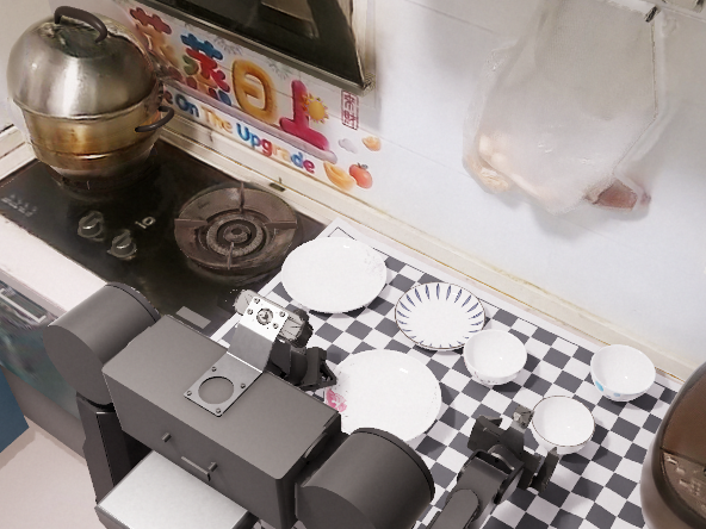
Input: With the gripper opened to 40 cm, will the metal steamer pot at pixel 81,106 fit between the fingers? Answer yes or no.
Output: yes
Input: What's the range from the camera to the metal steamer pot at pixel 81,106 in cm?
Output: 180
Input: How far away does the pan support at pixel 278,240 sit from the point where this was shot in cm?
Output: 187
